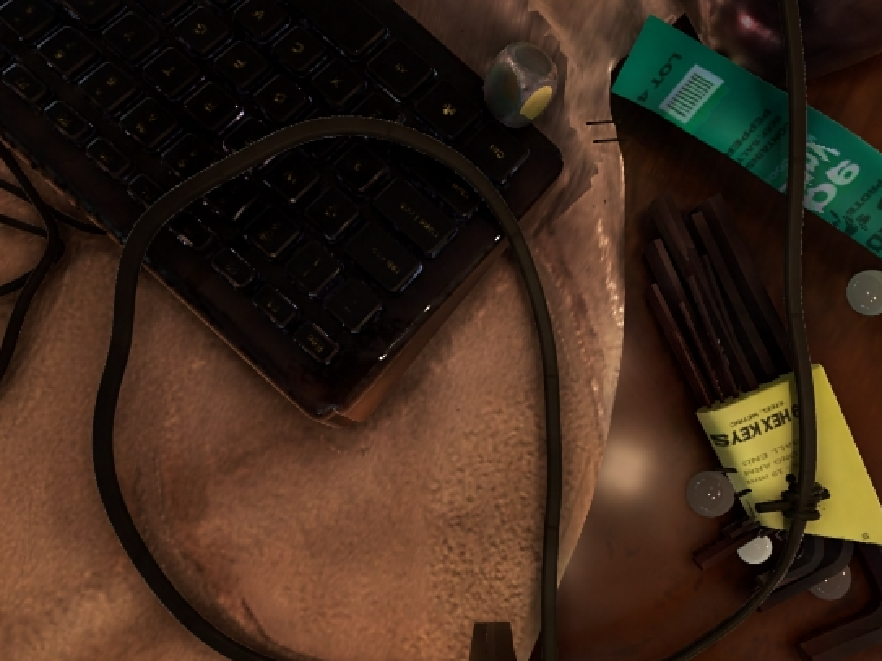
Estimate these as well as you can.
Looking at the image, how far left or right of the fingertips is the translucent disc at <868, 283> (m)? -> For the translucent disc at <868, 283>: 0.157 m right.
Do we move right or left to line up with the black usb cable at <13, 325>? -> From what I can see, left.
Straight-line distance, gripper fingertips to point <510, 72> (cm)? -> It's 19.0 cm.
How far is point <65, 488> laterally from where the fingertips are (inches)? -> 6.2 in left, approximately.
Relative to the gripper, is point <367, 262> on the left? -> yes
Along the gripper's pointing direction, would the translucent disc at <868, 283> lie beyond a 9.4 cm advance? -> no
